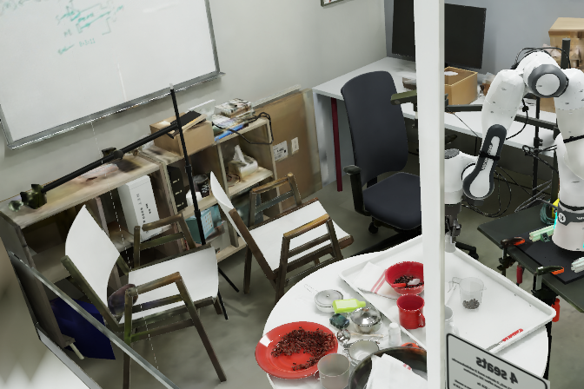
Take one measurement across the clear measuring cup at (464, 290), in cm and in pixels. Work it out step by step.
Actual size ≈ 9.0 cm
Edge pixels: (461, 301), (470, 277)
Size in the image = √((470 − 461)² + (301 − 277)²) = 26 px
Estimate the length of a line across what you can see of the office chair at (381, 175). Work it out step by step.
Actual size ≈ 98.6 cm
Edge pixels: (374, 71), (387, 247)
Size in the image = √((387 − 374)² + (247 − 71)²) = 176 px
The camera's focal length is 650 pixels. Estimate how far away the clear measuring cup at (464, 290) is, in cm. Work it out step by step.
Depth = focal length × actual size ÷ size in the image = 650 × 9.0 ÷ 26 = 225.0 cm
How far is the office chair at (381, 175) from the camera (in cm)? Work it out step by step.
Depth = focal length × actual size ÷ size in the image = 650 × 98.6 ÷ 176 = 364.1 cm
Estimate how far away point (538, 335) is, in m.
2.04
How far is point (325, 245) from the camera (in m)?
3.16
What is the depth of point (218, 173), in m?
3.55
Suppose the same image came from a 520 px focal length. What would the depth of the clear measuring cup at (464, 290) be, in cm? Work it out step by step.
Depth = focal length × actual size ÷ size in the image = 520 × 9.0 ÷ 26 = 180.0 cm
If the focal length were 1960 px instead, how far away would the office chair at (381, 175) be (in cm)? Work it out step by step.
Depth = focal length × actual size ÷ size in the image = 1960 × 98.6 ÷ 176 = 1098.0 cm
